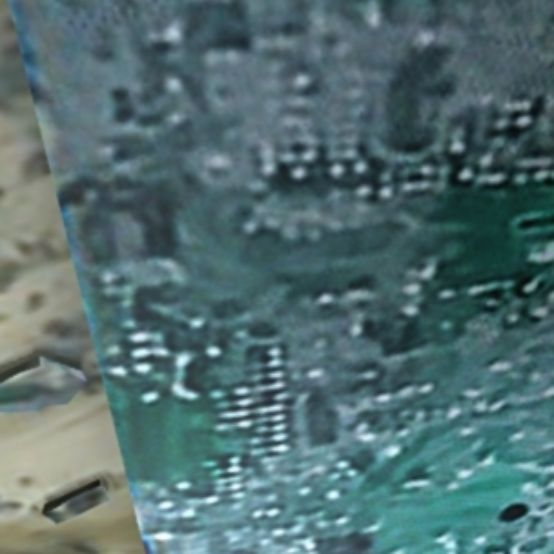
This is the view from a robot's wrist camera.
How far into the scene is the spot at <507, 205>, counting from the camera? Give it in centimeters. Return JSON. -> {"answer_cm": 12.1}
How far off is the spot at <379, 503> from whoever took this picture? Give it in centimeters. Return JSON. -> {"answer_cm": 15.3}
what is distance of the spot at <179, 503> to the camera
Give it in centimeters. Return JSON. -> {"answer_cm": 14.5}
